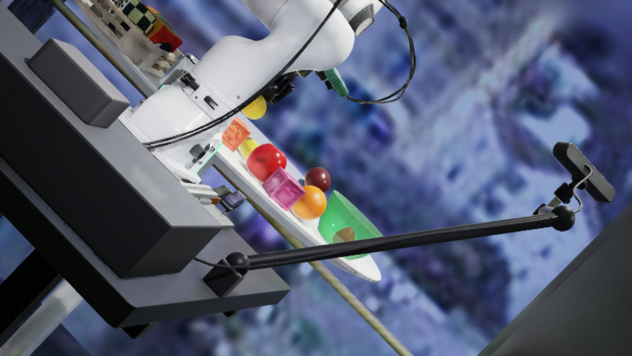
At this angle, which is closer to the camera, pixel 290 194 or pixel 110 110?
pixel 110 110

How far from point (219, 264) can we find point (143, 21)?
3.348 feet

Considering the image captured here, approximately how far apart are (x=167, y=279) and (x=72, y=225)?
0.270m

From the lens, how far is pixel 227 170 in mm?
3730

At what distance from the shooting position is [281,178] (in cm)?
376.9

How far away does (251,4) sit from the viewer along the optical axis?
3367mm

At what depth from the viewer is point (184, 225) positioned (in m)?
2.572

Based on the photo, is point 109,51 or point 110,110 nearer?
point 110,110

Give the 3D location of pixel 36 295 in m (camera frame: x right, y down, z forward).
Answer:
(-0.475, 0.199, 3.319)

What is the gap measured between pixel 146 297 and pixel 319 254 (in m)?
0.528

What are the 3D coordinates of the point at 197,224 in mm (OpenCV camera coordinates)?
(-161, 63, 2660)

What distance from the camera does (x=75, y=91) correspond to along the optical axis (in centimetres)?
259.2

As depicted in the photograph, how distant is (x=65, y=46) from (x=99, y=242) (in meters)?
0.301

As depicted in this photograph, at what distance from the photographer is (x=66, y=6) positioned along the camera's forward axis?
512.7 centimetres

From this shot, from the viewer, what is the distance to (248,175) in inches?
148.36

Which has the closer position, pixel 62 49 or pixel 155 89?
pixel 62 49

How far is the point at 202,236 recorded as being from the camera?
9.013ft
